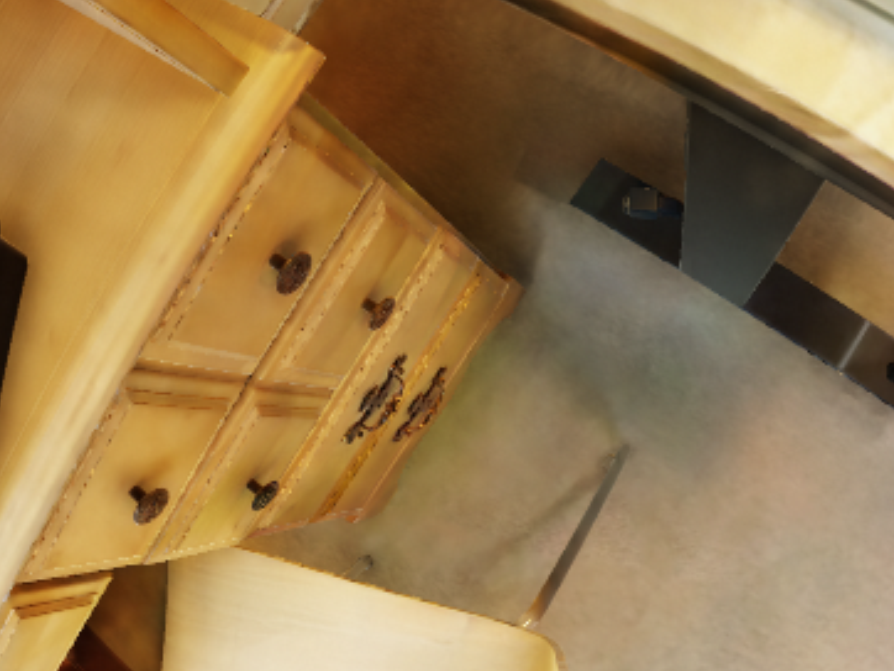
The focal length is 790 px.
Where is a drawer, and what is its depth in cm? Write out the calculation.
Position in the image: (319, 366)
Edges: (187, 555), (409, 203)
Span in pixels = √((409 - 187)² + (555 - 203)²) = 416 px
Physical span ≈ 34.6 cm
Depth = focal length · physical span / span in pixels = 790 · 34.6 / 416 = 65.7 cm
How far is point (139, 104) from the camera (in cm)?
41.6
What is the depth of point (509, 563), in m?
1.046
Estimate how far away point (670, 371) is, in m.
1.033
